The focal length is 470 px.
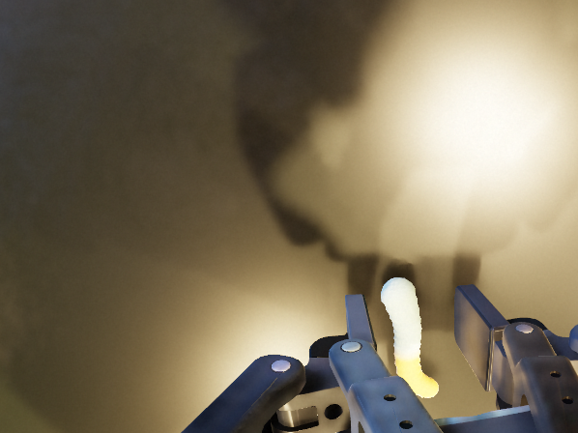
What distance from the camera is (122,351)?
0.183 metres

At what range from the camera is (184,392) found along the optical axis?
0.186 metres

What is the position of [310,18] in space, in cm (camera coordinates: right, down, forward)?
(0.7, -6.6, 14.9)

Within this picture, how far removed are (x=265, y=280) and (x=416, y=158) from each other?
0.228ft

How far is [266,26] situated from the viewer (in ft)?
0.494

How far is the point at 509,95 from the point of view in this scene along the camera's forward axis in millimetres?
151

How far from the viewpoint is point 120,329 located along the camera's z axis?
180mm

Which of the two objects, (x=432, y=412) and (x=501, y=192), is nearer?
(x=501, y=192)

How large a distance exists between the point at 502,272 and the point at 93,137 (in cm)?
16.1

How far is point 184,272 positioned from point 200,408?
62 millimetres

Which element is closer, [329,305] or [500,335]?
[500,335]

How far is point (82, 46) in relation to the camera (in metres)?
0.155

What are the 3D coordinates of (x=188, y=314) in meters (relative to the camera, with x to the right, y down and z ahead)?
(-0.039, 0.038, 0.177)

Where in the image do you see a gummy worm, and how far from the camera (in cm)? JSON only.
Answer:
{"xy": [405, 331], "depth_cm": 16.3}

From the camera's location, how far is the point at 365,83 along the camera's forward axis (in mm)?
153

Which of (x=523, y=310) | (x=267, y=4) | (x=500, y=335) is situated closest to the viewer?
(x=500, y=335)

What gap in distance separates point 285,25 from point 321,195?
0.060 metres

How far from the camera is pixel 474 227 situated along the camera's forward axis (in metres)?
0.163
